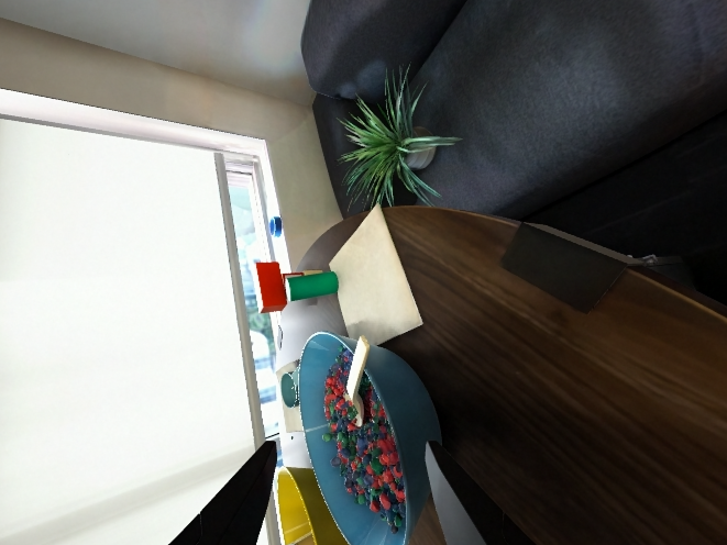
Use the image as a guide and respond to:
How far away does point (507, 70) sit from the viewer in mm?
824

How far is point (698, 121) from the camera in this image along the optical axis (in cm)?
72.0

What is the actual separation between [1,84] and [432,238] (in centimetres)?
146.6

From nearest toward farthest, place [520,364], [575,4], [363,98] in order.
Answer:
[520,364] < [575,4] < [363,98]

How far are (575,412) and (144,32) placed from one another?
1652mm

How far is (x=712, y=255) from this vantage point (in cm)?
78.7

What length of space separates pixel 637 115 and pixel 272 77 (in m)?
1.391

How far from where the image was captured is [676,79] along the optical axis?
585mm

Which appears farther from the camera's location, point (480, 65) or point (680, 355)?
point (480, 65)

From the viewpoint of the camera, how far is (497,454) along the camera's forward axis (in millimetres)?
176

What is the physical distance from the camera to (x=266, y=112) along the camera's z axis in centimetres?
135.8

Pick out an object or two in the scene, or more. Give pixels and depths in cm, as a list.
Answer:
- red block (266, 280): 32.9 cm
- spoon (355, 366): 17.9 cm
- green cylinder (295, 286): 31.0 cm
- potted plant (415, 146): 90.9 cm

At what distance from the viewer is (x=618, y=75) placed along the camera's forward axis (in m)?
0.645

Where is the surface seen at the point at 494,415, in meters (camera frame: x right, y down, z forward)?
(0.084, 0.095, 0.177)

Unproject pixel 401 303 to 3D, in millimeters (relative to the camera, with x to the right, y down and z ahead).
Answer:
(32, 29, 242)

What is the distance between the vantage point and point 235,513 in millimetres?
72

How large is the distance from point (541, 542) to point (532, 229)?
0.181m

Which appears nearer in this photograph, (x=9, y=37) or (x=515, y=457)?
(x=515, y=457)
